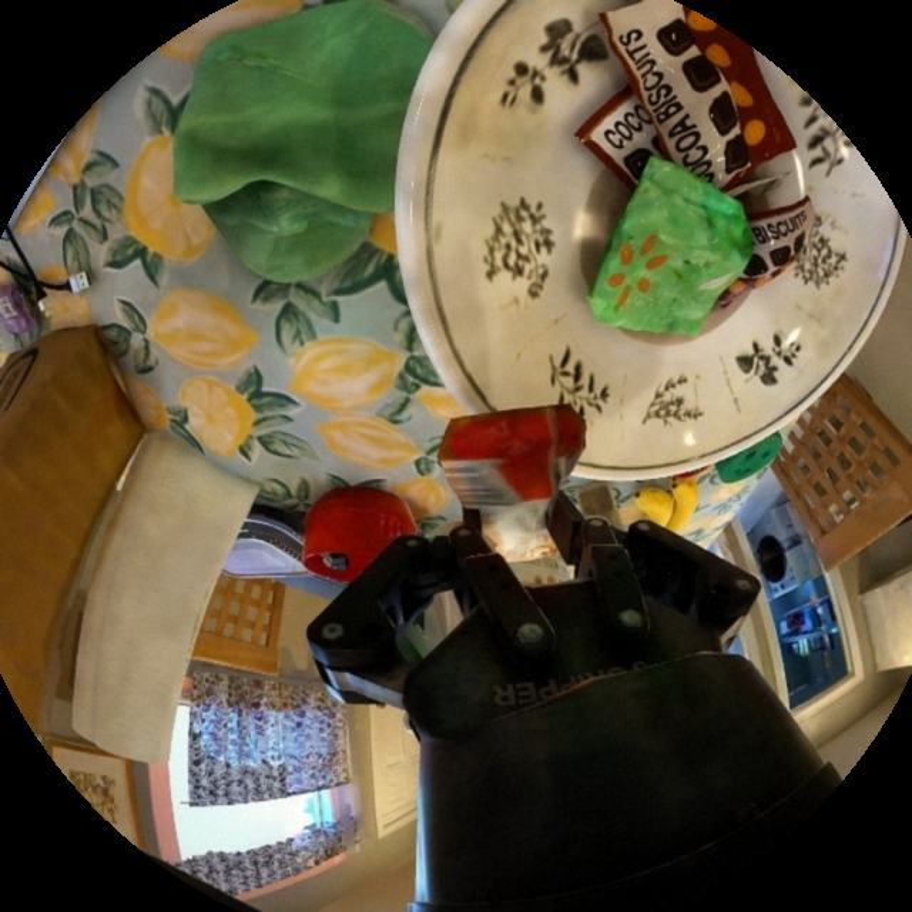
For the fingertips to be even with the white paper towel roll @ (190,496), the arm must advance 6.0 cm.
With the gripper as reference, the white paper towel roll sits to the left.
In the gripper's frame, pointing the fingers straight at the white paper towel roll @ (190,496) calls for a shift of 24.9 cm to the left and 2.4 cm down.
